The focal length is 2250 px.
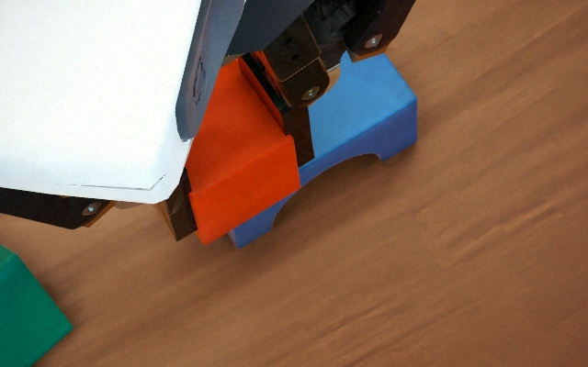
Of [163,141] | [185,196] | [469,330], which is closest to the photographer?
[163,141]

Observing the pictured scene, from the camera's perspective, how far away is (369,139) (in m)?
0.62

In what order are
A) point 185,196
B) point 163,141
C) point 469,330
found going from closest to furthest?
1. point 163,141
2. point 185,196
3. point 469,330

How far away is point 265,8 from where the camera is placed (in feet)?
1.42

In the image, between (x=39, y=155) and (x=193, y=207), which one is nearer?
(x=39, y=155)

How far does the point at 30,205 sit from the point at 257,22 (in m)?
0.09

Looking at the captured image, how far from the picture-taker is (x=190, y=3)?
0.35 meters

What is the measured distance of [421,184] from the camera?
2.083 ft

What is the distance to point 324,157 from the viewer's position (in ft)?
2.00

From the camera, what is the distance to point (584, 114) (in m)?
0.64

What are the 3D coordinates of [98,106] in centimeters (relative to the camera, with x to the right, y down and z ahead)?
(-3.1, -1.2, 35.3)

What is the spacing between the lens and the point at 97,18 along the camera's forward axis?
355 millimetres

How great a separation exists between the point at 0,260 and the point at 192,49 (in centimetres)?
26.7

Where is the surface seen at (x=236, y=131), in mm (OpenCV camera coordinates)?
(-14, -13, 550)

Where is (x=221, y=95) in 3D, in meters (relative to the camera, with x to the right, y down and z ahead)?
(-0.018, -0.022, 0.555)

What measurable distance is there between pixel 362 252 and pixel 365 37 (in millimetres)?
118

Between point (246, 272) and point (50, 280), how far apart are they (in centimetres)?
5.5

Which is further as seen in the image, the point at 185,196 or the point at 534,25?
the point at 534,25

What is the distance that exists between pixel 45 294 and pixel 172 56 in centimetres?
27.3

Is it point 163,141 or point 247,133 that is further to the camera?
point 247,133

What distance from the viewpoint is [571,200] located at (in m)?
0.63

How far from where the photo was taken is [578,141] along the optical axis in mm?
638

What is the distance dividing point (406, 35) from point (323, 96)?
50 millimetres
